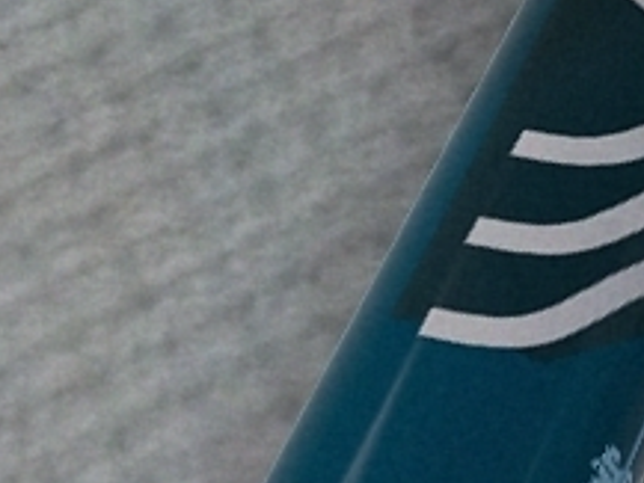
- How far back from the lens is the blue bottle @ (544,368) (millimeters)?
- 266mm.
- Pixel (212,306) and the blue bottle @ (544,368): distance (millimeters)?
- 65mm.
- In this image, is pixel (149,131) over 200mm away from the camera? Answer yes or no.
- Yes.
